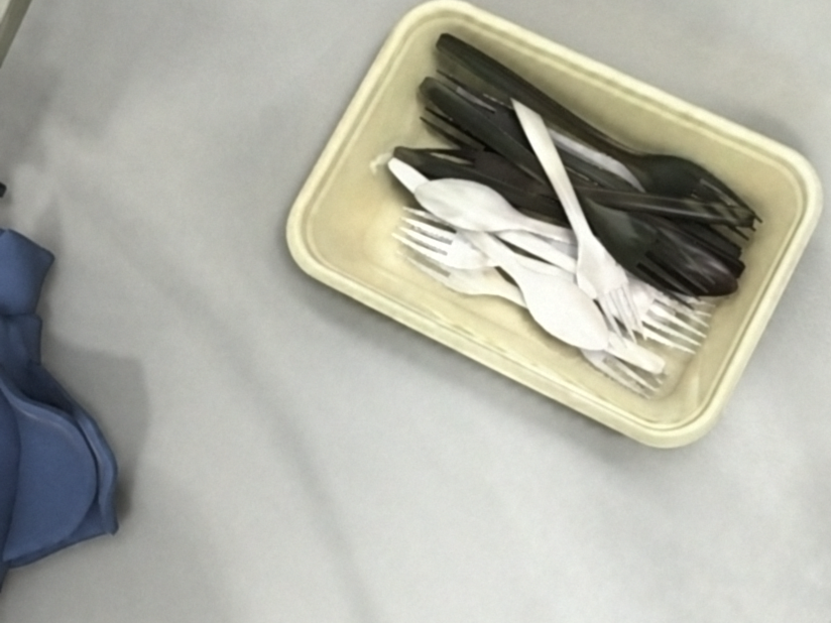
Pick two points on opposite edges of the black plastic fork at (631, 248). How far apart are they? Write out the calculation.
Physical size ≈ 2.5 cm
Edge pixels: (619, 265), (651, 223)
Size in pixels = sqrt((651 - 619)^2 + (265 - 223)^2) = 53 px
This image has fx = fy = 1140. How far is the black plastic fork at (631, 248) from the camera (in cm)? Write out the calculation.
Distance = focal length * physical size / size in pixels = 1140 * 2.5 / 53 = 53.8 cm
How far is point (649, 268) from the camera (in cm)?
54.3
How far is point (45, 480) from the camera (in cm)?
55.1
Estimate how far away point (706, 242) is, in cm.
55.2
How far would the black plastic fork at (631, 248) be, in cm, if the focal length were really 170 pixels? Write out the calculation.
Distance = focal length * physical size / size in pixels = 170 * 2.5 / 53 = 8.0 cm
